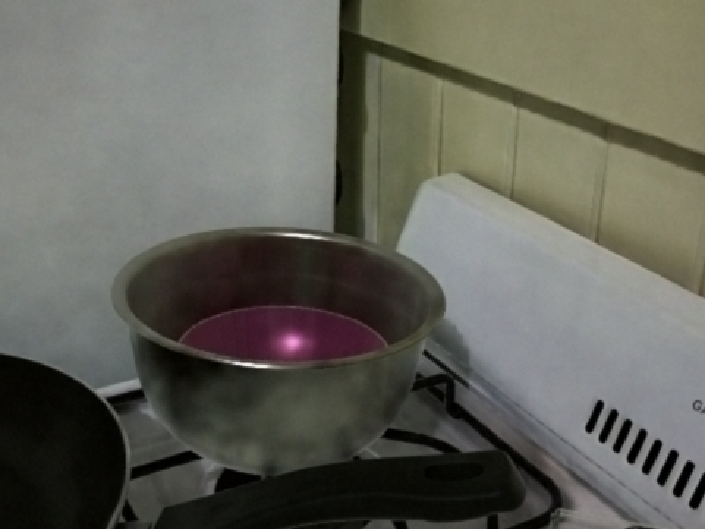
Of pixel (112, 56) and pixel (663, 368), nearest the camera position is pixel (663, 368).
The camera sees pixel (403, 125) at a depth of 0.81 m.
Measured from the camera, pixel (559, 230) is 0.64 m away.
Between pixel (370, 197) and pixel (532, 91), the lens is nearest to pixel (532, 91).
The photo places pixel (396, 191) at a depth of 0.84 m.
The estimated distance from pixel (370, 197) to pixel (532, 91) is 0.26 m.
